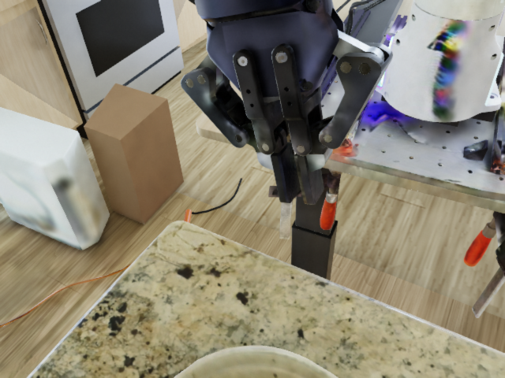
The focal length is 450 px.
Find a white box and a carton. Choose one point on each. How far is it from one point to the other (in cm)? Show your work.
White box: at (54, 203), depth ≈ 159.3 cm
Carton: at (142, 175), depth ≈ 172.2 cm
Difference in the image plane ≈ 29.6 cm
Depth difference = 172.2 - 159.3 = 12.9 cm
Distance = sqrt(difference in the image plane^2 + depth difference^2) = sqrt(29.6^2 + 12.9^2) = 32.3 cm
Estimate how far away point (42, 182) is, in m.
1.53
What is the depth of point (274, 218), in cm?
183.1
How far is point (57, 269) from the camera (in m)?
1.70
